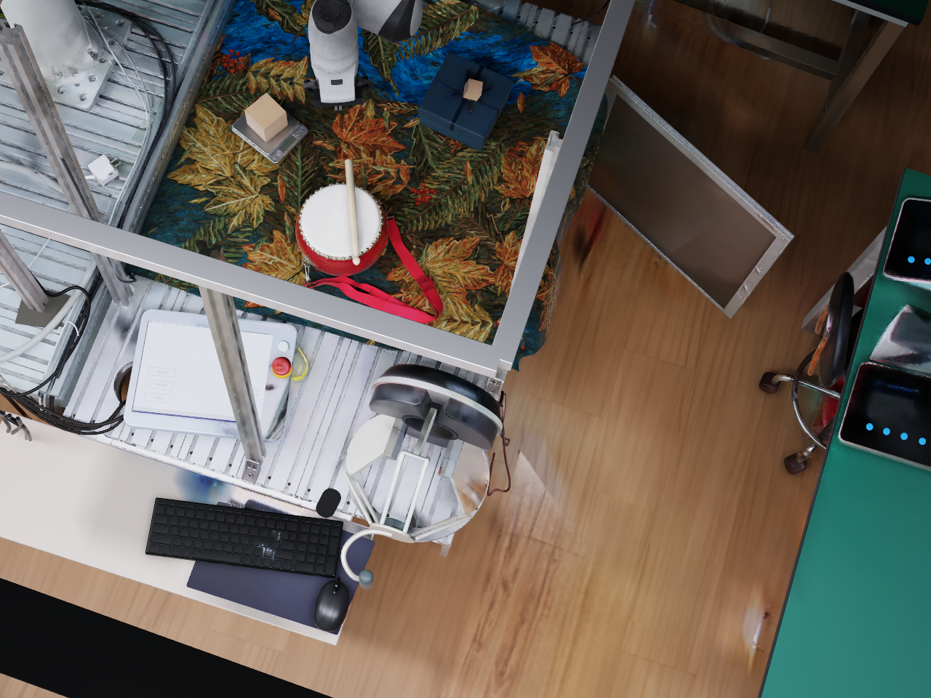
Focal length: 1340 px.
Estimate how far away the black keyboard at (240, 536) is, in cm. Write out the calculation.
Physical size ≈ 35.8 cm
Opposite edges: (150, 525), (339, 550)
Size in pixels = √((339 − 150)² + (550 − 525)²) = 191 px
Distance from the camera = focal length × physical size ÷ size in pixels = 1340 × 35.8 ÷ 191 = 251.2 cm
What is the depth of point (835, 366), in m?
2.744
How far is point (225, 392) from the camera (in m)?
2.587
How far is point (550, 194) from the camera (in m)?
1.649
